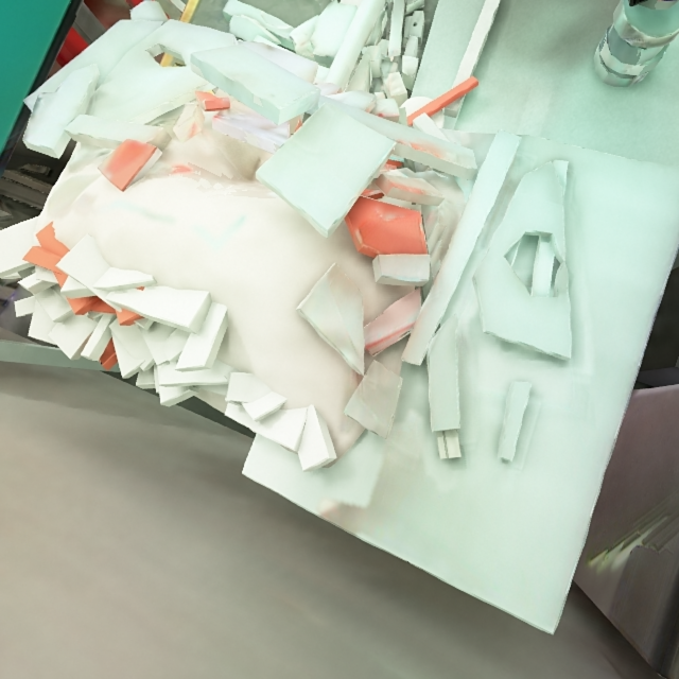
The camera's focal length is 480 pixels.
### How far does the thin salmon-red strip at pixel (432, 105) lie from the point of view of this shot?
(1) 60.9 in
(2) 28.1 in
(3) 12.9 in
2

### How far does the rectangular block at pixel (449, 446) lie from the point of view of this shot?
(1) 30.9 in
(2) 48.2 in
(3) 12.7 in
(4) 19.8 in
4

### How far does the point at (152, 629) lie from the point of view of this shot?
(1) 72.1 in
(2) 35.7 in
(3) 17.7 in
(4) 8.7 in
3

### How far does the point at (664, 20) lie from the point of view of this shot?
(1) 24.2 in
(2) 11.4 in
1

### How far does the point at (554, 233) lie from the point of view of this shot?
(1) 2.5 in
(2) 9.9 in
(3) 5.0 in
(4) 19.7 in
4

